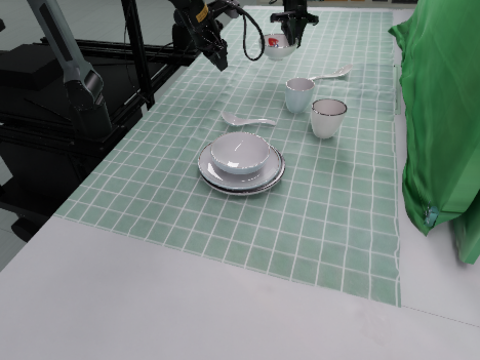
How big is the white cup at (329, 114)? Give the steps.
Physical size ≈ 9.2 cm
Edge pixels: (329, 98), (329, 137)
Size in pixels = 137 - 98 = 39 px
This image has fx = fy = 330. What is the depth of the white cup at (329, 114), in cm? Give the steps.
Distance from the camera = focal length * physical size / size in pixels = 330 * 9.2 / 39 = 77.8 cm
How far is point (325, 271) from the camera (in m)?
0.552
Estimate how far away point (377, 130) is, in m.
0.806
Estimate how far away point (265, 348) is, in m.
0.475
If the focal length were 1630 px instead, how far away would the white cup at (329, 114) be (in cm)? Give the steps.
Distance from the camera = focal length * physical size / size in pixels = 1630 * 9.2 / 39 = 384.5 cm
